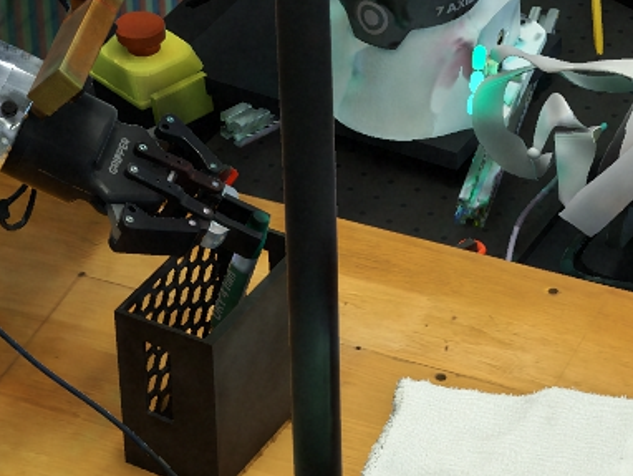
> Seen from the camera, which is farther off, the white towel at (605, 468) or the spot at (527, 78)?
the spot at (527, 78)
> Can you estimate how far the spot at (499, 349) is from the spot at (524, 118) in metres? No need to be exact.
about 0.4 m
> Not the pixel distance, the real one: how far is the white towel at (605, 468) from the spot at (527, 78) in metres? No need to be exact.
about 0.6 m
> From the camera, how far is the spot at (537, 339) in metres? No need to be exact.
about 2.2 m
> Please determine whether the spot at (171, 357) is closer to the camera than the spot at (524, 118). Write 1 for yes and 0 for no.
1
